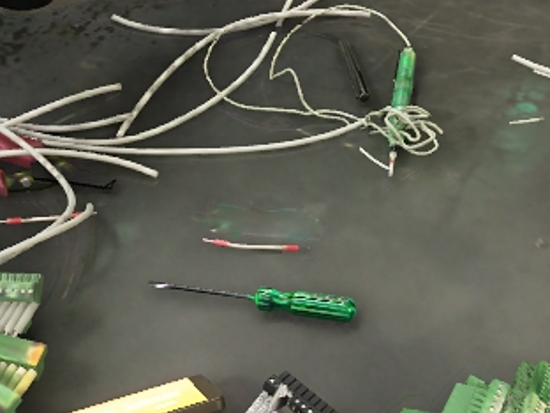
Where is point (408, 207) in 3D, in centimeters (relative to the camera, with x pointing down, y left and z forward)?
(0.1, -9.5, 104.8)

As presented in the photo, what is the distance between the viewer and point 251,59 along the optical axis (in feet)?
3.896

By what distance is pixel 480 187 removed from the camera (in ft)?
3.472

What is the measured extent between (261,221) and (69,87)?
0.751ft

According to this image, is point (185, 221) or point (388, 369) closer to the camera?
point (388, 369)

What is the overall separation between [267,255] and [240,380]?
115 millimetres

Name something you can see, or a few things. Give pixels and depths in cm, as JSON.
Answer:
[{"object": "red handled wire stripper", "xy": [39, 179], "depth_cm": 108.3}]

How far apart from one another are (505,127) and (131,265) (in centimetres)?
30.4

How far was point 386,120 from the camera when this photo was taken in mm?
1079

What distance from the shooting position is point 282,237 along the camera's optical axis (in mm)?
1033

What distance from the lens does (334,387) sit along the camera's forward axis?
930 millimetres

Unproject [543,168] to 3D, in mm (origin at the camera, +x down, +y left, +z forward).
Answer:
(-28, -196, 1069)

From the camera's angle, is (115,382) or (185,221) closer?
(115,382)

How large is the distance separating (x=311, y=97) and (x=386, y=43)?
0.299 ft

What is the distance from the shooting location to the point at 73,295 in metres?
1.003

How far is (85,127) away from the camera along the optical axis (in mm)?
1130

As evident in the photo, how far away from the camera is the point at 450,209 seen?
1.044m
